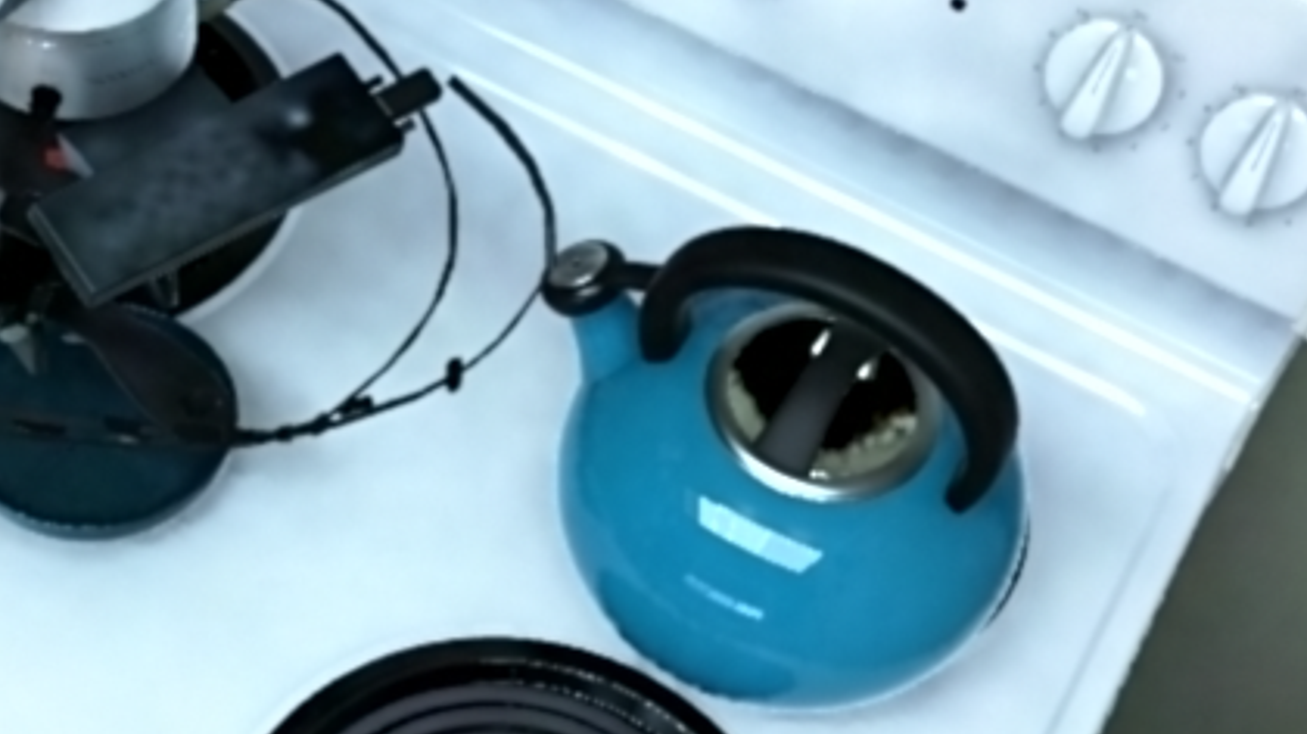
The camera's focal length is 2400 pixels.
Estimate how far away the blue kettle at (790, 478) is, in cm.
99.8
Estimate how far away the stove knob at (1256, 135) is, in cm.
103.2
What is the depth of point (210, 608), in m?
1.034
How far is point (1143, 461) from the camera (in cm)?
113.8
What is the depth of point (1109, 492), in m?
1.125
